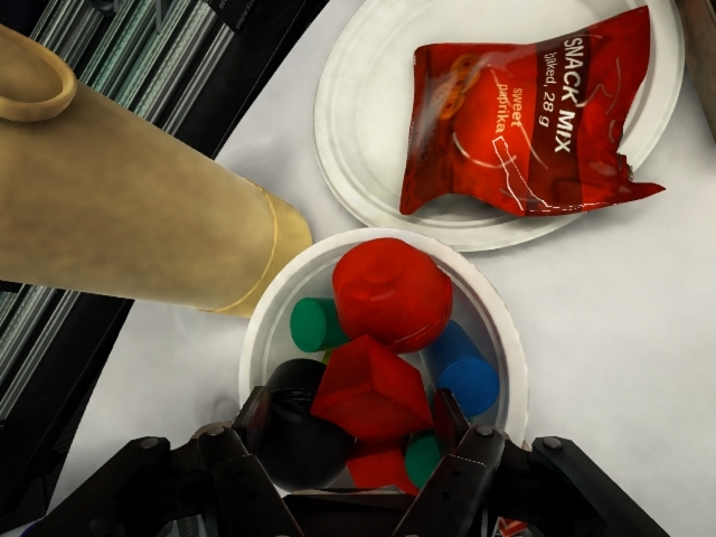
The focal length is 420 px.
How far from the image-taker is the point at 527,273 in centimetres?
24.6

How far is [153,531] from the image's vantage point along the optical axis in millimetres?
119

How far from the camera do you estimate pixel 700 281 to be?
0.696 ft

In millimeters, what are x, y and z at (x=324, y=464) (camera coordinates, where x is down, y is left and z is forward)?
(89, 15, 191)

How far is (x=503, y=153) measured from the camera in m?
0.211

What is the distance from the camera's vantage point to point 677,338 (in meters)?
0.211

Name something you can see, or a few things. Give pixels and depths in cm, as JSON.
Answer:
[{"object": "red chips bag", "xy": [524, 130], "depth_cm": 21.0}, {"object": "red block", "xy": [358, 382], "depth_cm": 17.6}]

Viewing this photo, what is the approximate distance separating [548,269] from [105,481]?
22.7cm

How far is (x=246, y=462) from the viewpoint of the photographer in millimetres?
108

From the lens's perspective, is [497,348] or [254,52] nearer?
[497,348]

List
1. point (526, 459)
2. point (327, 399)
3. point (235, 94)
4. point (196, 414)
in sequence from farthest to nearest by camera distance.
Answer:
point (235, 94), point (196, 414), point (327, 399), point (526, 459)

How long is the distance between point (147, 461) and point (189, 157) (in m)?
0.147

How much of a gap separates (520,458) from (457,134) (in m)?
0.162

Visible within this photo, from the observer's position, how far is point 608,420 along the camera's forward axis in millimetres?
217

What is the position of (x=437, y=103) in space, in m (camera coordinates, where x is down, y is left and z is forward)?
(-0.100, -0.048, 0.253)

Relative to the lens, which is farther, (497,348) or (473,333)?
(473,333)

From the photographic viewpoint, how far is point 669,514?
0.200 metres

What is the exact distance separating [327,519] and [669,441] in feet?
0.634
